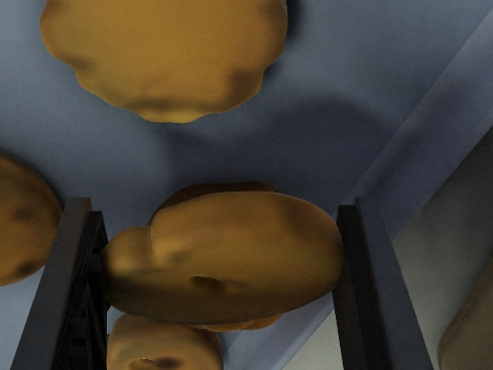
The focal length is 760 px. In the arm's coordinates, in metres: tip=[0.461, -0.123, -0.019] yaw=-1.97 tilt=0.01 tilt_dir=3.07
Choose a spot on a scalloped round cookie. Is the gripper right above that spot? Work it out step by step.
Scalloped round cookie: at (210, 7)
Where the gripper would land: (222, 130)
Offset right in the picture ≈ -0.003 m
Offset up in the picture ≈ 0.037 m
Picture right, in the arm's axes = (cos(yaw), sin(yaw)) = (cos(-1.97), sin(-1.97)) = (-0.389, -0.921)
Picture up, in the arm's axes = (-sin(yaw), cos(yaw)) = (0.921, -0.389)
Move = offset right * picture right + offset up * picture up = -0.003 * (-0.389, -0.921) + 0.037 * (0.921, -0.389) = (0.035, -0.012) m
New position = tip + move = (0.461, -0.123) + (0.035, -0.012) = (0.496, -0.135) m
Length of the move = sqrt(0.035^2 + (-0.012)^2) = 0.037 m
Lined up (within 0.02 m)? 0.037 >= 0.02, so no
